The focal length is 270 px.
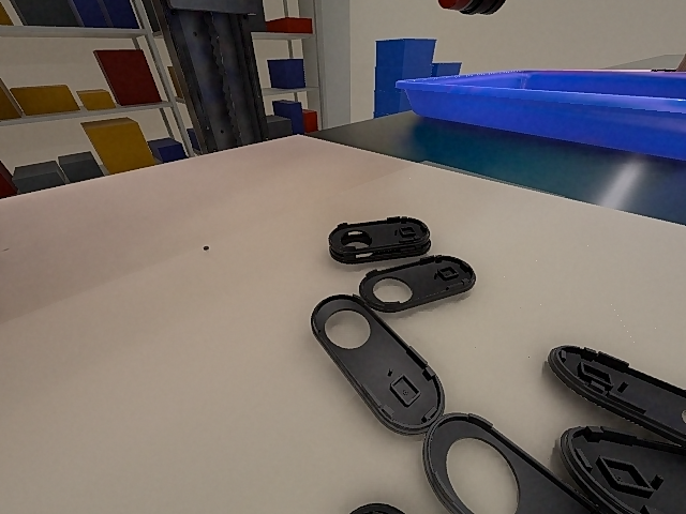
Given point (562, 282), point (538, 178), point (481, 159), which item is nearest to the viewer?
point (562, 282)

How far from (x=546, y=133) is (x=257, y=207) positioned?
208 millimetres

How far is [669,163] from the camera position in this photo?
5.86 inches

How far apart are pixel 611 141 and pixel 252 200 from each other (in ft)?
0.71

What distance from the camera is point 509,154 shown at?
0.17 meters

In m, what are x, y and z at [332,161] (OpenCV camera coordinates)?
(-0.006, -0.060, 0.166)

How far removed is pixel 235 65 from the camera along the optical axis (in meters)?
0.52

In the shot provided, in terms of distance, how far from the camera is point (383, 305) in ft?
0.21

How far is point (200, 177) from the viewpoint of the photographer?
0.488ft

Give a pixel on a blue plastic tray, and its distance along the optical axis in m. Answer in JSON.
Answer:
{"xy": [592, 115], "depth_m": 0.163}

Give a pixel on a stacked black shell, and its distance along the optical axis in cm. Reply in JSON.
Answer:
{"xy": [390, 235], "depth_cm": 8.6}

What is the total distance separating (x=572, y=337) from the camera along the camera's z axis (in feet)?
0.20

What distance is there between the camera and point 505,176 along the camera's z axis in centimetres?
14.0

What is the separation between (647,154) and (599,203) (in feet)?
0.33

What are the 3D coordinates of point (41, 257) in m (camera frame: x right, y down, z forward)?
(-0.102, 0.000, 0.090)

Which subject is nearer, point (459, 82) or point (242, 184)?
point (242, 184)

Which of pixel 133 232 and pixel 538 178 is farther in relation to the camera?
pixel 538 178

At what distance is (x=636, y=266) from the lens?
0.08m

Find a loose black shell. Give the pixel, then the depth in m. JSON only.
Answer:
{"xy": [426, 282], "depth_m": 0.071}

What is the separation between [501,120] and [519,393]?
227mm
